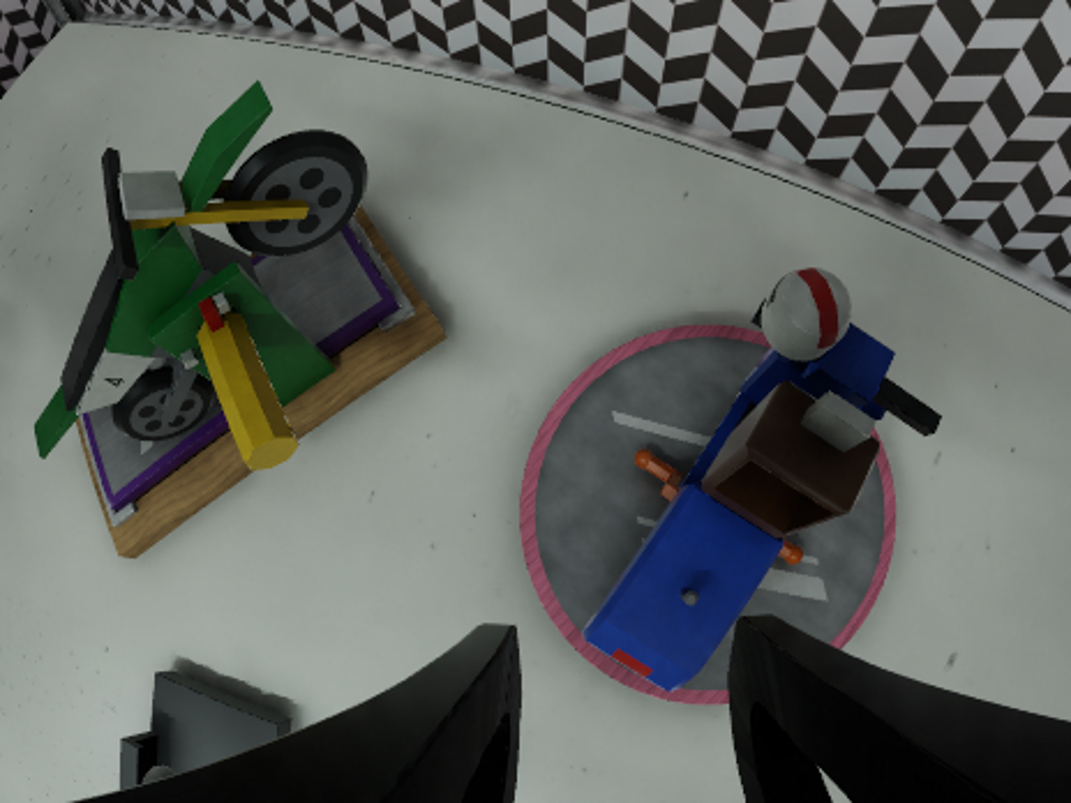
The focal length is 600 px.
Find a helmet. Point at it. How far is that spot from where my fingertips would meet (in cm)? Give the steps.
Where the fingertips would meet: at (626, 656), depth ≈ 8.2 cm
Helmet: at (788, 324), depth ≈ 13.4 cm
Forward = object depth - fingertip depth = 13.4 - 8.2 = 5.2 cm
Right of the fingertips ≈ 4.1 cm
Down from the fingertips ≈ -5.2 cm
Distance = √(forward² + right² + down²) = √(5.2² + 4.1² + (-5.2)²) = 8.4 cm
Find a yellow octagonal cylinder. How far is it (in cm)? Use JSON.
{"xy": [245, 368], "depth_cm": 16.7}
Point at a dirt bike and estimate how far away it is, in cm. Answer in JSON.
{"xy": [301, 183], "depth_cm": 17.6}
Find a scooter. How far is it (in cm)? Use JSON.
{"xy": [712, 543], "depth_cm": 17.7}
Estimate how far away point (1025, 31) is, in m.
0.207
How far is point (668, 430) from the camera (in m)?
0.239
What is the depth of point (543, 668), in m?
0.221
